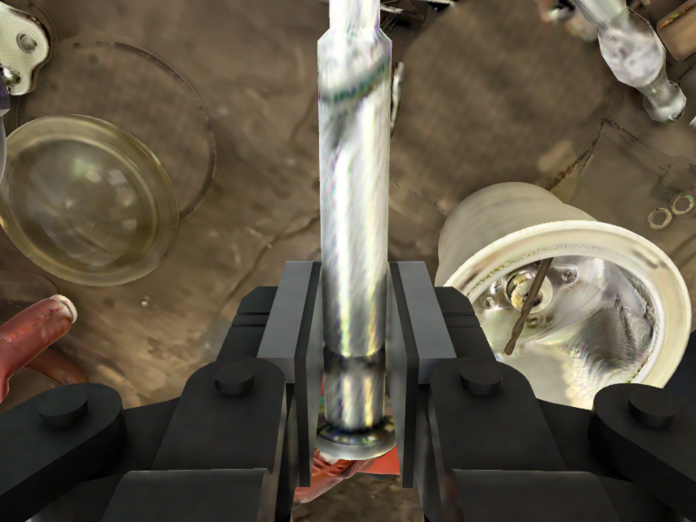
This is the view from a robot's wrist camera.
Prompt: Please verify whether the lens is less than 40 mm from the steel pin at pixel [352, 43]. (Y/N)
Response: N

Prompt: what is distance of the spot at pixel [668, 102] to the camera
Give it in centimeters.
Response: 31.4 cm

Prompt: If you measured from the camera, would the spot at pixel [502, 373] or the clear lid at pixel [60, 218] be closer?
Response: the spot at pixel [502, 373]

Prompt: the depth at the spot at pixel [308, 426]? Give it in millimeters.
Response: 84 mm

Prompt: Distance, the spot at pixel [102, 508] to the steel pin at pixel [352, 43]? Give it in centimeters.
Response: 7.1 cm

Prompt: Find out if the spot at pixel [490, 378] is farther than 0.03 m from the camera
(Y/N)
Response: Y

